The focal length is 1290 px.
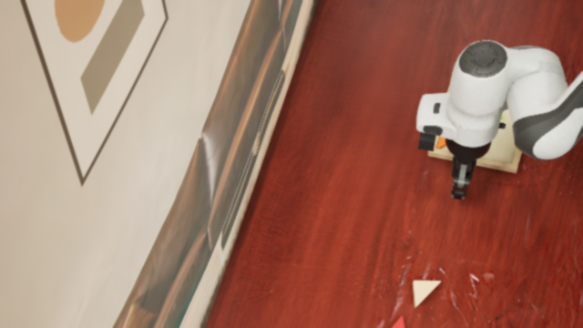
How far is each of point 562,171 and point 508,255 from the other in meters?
0.20

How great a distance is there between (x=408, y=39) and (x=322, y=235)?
0.48m

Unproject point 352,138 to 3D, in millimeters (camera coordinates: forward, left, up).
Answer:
(2350, -112, 46)

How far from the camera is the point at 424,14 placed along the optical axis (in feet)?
8.28

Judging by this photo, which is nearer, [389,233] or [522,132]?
[522,132]

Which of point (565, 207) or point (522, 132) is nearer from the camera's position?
point (522, 132)

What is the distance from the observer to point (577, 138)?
6.345 feet

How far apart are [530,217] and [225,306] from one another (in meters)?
0.55

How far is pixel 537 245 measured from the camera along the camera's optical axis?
7.161ft

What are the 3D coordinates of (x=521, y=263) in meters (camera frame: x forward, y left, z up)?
(2.163, -0.385, -0.167)

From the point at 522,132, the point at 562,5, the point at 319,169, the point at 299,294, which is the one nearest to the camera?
the point at 522,132

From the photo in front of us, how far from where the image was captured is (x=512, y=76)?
6.410 ft

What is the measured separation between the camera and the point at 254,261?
2206 millimetres

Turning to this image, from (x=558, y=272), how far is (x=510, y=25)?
1.844ft

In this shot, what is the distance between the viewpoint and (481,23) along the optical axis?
249.7 cm

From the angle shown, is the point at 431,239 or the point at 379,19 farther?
the point at 379,19

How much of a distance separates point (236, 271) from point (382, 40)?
58.0 cm

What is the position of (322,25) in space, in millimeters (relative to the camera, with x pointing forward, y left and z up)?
(2525, -61, 272)

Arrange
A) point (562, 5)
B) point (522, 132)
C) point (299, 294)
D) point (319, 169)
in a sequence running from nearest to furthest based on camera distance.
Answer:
point (522, 132), point (299, 294), point (319, 169), point (562, 5)

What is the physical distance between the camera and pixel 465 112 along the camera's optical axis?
198.8 cm

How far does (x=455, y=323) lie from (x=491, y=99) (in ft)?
1.28

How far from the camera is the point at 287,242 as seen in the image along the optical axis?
2.22m

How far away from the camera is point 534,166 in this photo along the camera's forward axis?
2.28 metres
